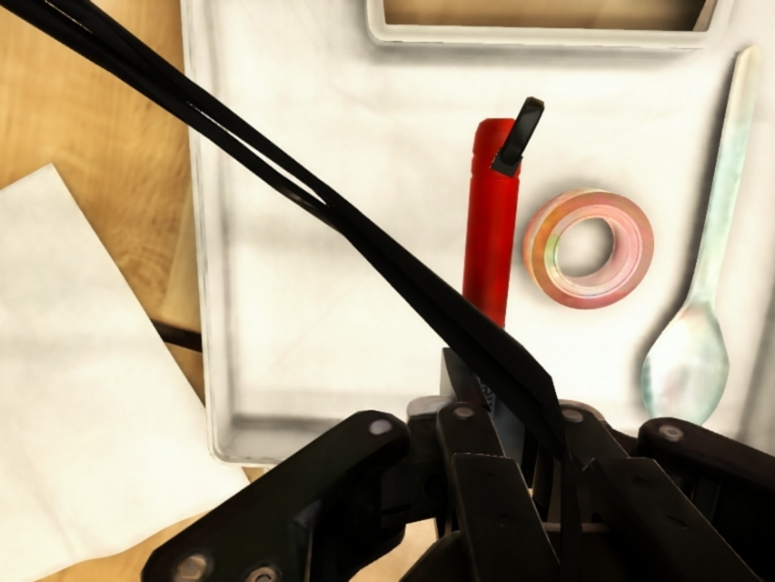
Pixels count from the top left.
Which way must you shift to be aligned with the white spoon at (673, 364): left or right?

Right.

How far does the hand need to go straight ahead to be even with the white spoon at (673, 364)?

About 7 centimeters.

